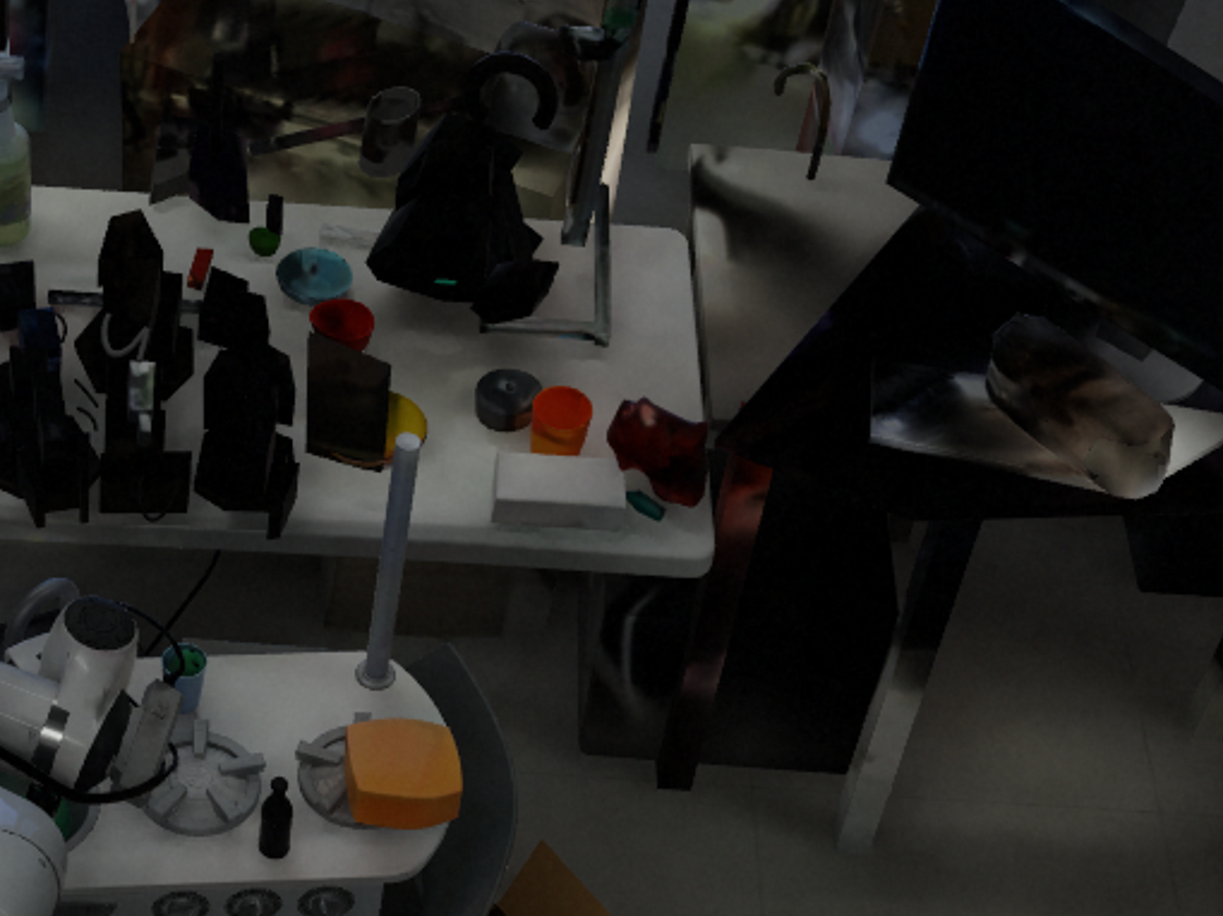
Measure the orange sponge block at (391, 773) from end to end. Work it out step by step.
True span ≈ 11.7 cm
Edges: (345, 773), (460, 773)
Span in pixels = 460 - 345 = 115 px
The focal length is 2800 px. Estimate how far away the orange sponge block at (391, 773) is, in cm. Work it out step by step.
Depth = focal length × true span / span in pixels = 2800 × 11.7 / 115 = 284.9 cm
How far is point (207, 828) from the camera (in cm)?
286.9
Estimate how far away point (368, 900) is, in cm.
290.1
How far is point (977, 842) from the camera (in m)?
4.050
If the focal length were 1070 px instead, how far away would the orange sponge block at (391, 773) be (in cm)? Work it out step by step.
Depth = focal length × true span / span in pixels = 1070 × 11.7 / 115 = 108.9 cm
